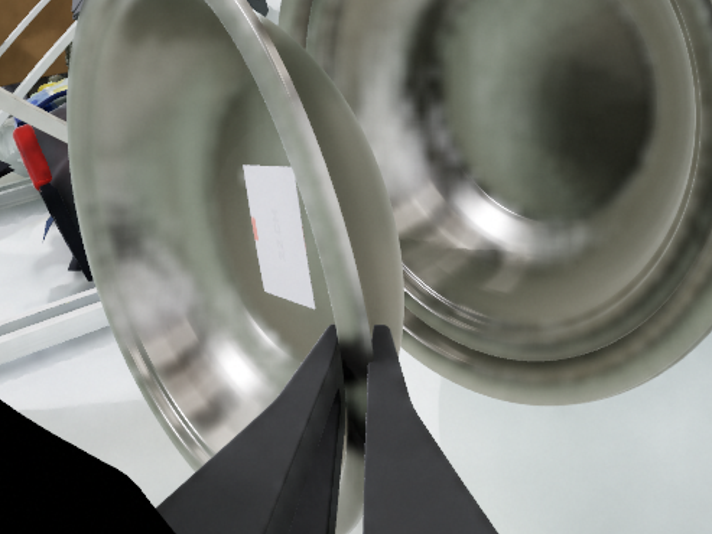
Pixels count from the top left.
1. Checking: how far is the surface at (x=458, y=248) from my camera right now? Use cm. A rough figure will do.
Along the camera's viewing axis, the surface at (x=458, y=248) is 28 cm out.
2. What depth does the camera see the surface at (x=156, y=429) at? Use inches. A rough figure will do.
The distance from the camera to the surface at (x=156, y=429) is 22 in.
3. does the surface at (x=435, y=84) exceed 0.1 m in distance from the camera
yes
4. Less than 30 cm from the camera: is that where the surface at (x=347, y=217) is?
yes
